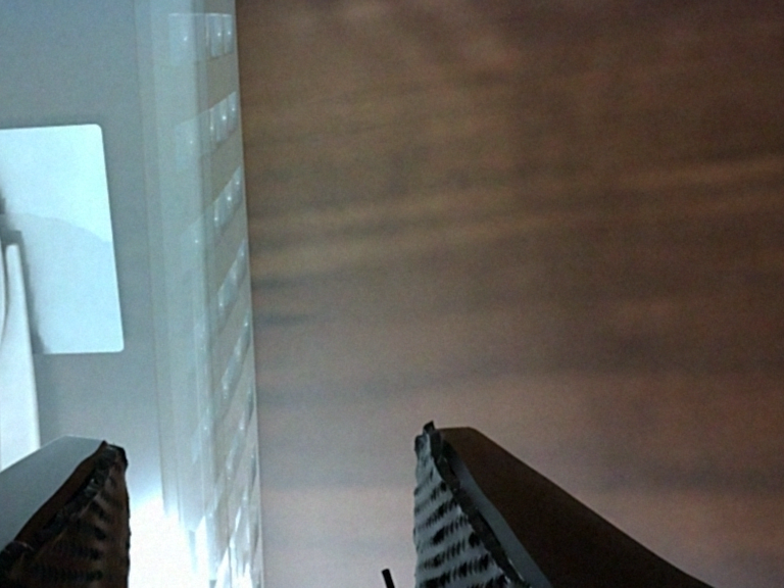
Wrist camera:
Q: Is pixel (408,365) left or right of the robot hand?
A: right
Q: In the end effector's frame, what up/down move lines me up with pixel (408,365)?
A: 58 mm down
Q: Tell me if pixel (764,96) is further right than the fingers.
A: yes
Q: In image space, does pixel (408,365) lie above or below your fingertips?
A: above
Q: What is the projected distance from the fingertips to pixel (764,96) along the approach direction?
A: ~124 mm
